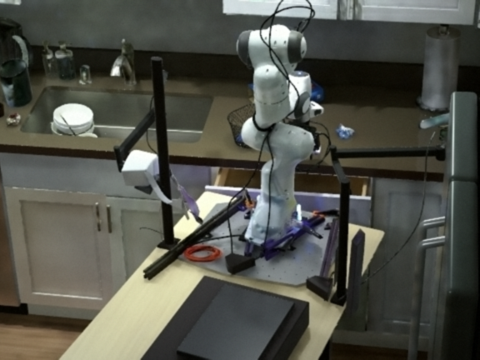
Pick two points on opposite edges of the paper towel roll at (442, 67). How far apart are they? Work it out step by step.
Actual size: about 12.7 cm
Edge pixels: (424, 66), (458, 68)
Apparent size = sqrt((458 - 424)^2 + (68 - 66)^2) = 34 px
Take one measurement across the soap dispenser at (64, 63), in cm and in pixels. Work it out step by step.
Actual size: about 17.2 cm
Edge pixels: (62, 40), (67, 79)
Apparent size = sqrt((67 - 62)^2 + (79 - 40)^2) = 39 px
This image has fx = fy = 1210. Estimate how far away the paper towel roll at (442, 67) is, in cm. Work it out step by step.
Distance = focal length * actual size / apparent size = 1210 * 12.7 / 34 = 452.0 cm
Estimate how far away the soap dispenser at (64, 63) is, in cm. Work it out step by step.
Distance = focal length * actual size / apparent size = 1210 * 17.2 / 39 = 533.6 cm
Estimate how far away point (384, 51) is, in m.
4.823
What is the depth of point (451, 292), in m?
2.416
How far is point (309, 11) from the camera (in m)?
4.440
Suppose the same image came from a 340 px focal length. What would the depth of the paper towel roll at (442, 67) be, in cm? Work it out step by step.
Distance = focal length * actual size / apparent size = 340 * 12.7 / 34 = 127.0 cm
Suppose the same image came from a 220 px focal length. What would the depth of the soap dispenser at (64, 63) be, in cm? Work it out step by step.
Distance = focal length * actual size / apparent size = 220 * 17.2 / 39 = 97.0 cm
